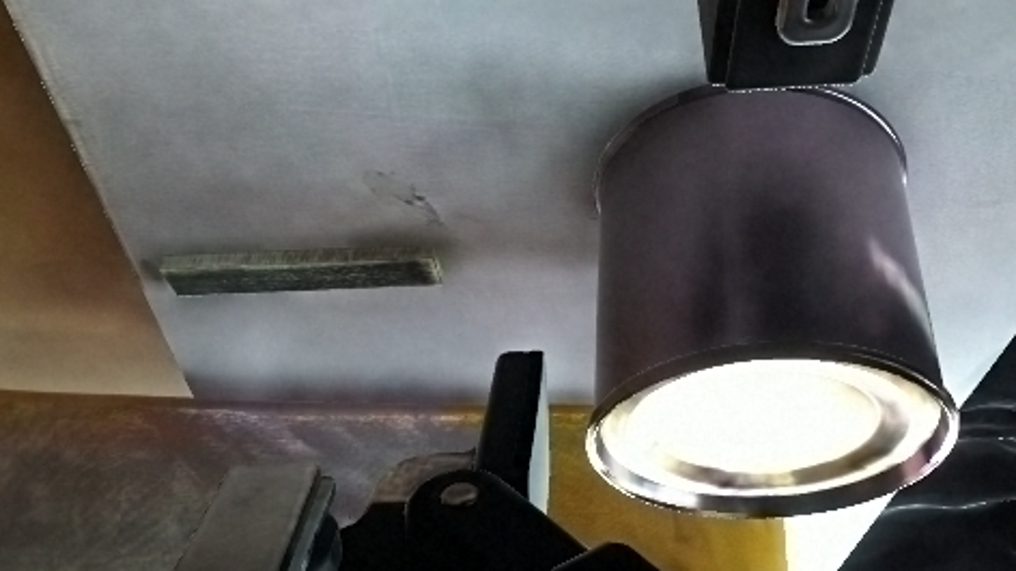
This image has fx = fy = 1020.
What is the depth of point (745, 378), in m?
0.154
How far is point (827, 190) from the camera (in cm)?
16.1
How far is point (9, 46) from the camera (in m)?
0.197
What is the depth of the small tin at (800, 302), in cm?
16.3
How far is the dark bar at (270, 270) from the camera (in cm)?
21.5
